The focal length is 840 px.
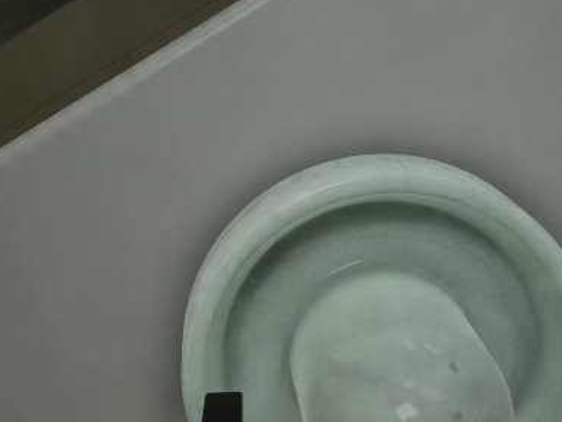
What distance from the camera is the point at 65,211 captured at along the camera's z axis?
0.211m

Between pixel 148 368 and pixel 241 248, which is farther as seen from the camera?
pixel 148 368

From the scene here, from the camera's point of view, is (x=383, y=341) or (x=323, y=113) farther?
(x=323, y=113)

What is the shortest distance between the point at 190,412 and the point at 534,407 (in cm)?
8.7

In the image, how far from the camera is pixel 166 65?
20.5cm

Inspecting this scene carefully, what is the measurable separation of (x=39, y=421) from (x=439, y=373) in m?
0.115

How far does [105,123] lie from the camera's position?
0.207m

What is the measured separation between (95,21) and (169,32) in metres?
0.092

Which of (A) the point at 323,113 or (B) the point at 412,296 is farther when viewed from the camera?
(A) the point at 323,113

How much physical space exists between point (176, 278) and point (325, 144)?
51mm

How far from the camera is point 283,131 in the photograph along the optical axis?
0.209 metres

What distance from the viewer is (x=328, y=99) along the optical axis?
0.682 ft

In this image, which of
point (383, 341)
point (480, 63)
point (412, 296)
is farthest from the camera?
point (480, 63)

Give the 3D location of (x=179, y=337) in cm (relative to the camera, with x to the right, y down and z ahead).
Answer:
(-2.7, 3.3, 21.8)

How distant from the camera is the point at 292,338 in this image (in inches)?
8.25

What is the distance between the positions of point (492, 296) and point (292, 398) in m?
0.057

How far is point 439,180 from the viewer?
190 mm

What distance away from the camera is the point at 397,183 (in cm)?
18.9

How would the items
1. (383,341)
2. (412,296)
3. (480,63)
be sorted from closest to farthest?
(383,341)
(412,296)
(480,63)

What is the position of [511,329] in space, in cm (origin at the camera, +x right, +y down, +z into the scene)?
(5.8, 3.0, 21.4)

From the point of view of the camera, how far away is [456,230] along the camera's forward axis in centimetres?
20.8

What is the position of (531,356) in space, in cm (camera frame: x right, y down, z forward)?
(6.4, 3.7, 21.5)

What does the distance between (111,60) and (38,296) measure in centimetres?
87.4
